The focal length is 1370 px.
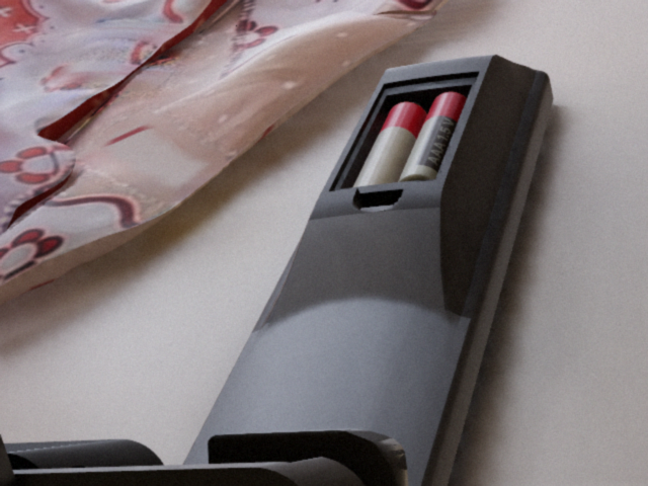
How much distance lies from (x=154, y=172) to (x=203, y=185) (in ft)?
0.058

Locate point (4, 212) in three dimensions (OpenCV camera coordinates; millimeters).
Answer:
(-82, -8, 353)

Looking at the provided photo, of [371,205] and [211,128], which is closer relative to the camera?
[371,205]

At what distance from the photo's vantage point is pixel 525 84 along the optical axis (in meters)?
0.347

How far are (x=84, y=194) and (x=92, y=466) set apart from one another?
23.8cm

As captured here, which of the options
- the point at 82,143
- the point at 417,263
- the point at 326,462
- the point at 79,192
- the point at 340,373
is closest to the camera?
the point at 326,462

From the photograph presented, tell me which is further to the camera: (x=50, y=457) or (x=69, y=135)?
(x=69, y=135)

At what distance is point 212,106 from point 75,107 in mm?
46

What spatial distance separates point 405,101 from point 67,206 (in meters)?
0.091

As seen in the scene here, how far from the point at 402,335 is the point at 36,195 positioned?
5.41 inches

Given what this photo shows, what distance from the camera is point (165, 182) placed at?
36.1cm

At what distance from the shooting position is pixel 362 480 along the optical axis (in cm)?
13.4

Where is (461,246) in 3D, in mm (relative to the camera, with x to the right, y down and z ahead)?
(28, 1, 279)

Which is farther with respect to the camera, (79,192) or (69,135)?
(69,135)

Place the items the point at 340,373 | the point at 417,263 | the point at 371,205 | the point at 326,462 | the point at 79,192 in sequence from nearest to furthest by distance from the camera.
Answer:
the point at 326,462, the point at 340,373, the point at 417,263, the point at 371,205, the point at 79,192

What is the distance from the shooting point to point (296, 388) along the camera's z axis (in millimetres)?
251

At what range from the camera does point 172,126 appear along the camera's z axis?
389 millimetres

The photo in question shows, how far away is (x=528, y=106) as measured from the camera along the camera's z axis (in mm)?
339

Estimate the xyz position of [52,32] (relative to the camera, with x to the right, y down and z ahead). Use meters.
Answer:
(-0.093, -0.072, 0.466)

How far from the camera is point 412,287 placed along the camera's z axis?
270 mm

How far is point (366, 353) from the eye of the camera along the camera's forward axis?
0.255 metres

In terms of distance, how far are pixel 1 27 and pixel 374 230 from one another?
0.234m

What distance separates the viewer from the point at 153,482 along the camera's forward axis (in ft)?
0.362
